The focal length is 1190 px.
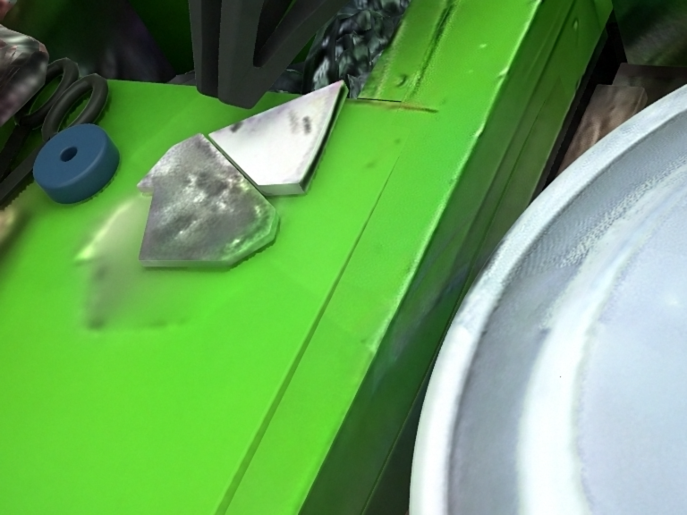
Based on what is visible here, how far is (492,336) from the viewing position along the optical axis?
322 mm

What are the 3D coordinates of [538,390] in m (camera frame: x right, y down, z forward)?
(0.048, 0.033, 0.295)

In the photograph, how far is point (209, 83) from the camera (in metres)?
0.406

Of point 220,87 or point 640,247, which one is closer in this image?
point 640,247

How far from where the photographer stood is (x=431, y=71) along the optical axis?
412 mm

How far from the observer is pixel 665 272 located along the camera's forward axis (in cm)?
29.3

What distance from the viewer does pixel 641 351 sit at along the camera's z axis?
28.2 centimetres

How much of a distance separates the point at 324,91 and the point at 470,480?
0.171m

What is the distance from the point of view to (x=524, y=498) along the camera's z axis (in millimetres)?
280

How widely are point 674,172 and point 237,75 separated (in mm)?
151

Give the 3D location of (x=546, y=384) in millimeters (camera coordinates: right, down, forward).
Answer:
(50, 31, 294)

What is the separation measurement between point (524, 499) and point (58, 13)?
39.4 centimetres

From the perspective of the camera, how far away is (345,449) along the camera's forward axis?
347 mm

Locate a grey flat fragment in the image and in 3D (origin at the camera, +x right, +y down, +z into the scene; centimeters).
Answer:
[204,185], at (-4.8, -2.5, 41.4)

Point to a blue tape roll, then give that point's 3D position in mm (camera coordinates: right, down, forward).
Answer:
[87, 149], at (-95, -40, 441)

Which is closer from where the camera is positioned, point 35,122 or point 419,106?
point 419,106

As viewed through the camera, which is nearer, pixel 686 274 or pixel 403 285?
pixel 686 274

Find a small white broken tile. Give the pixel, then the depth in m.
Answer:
(302, 127), 0.411 m

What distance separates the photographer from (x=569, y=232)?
0.328m
